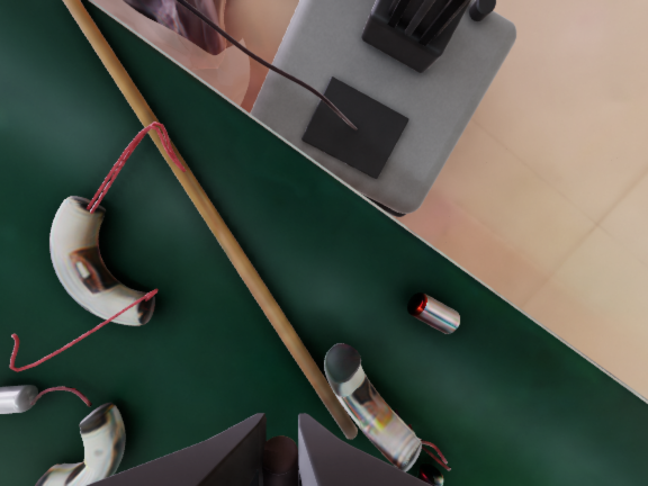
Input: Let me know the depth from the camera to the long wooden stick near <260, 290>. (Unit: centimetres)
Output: About 11.3 centimetres
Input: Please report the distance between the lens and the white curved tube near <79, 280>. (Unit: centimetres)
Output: About 9.6 centimetres
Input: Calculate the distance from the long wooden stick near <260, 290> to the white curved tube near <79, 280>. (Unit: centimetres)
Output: About 7.0 centimetres
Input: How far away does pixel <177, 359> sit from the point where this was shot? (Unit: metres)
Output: About 0.120 metres
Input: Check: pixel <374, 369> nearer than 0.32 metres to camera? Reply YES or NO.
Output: YES
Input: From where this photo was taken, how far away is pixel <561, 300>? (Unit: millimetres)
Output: About 994 millimetres
